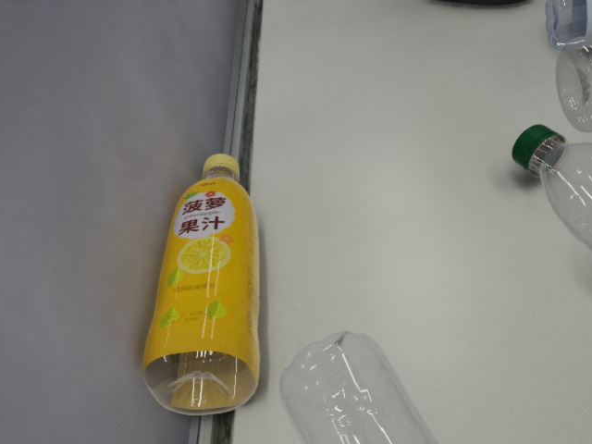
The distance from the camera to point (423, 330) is 0.354 meters.
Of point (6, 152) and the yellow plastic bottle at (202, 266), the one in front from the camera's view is point (6, 152).
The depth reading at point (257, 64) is 0.662 meters.
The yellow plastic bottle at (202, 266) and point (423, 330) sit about 0.145 meters from each other.
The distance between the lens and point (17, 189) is 0.246 meters.
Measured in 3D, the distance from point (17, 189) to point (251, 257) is 0.166 meters.
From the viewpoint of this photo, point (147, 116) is 0.398 meters away.
